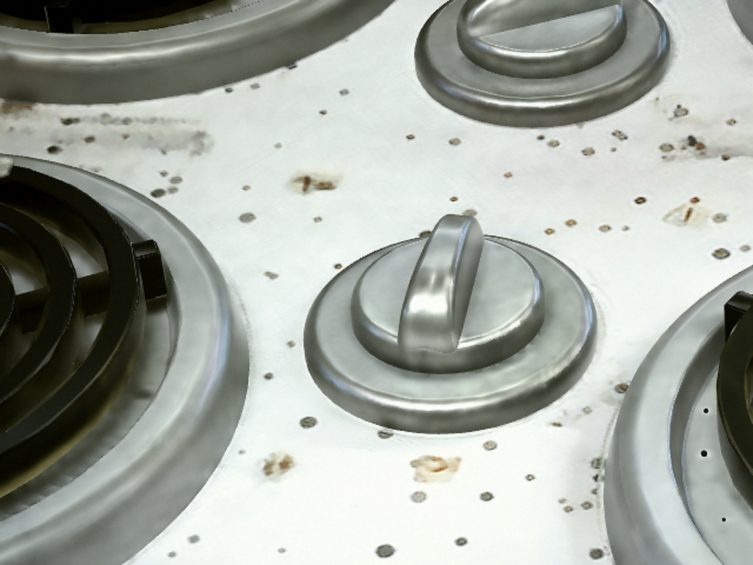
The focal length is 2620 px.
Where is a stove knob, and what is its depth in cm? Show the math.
Location: (420, 323)
Endpoints: (370, 354), (524, 256)
Size in pixels = √((524 − 370)² + (354 − 256)²) = 183 px
Physical size ≈ 3.5 cm
Distance from the camera = focal length × physical size / size in pixels = 2620 × 3.5 / 183 = 50.1 cm
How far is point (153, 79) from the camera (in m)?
0.551
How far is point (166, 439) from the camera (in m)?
0.447
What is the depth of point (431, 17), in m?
0.559
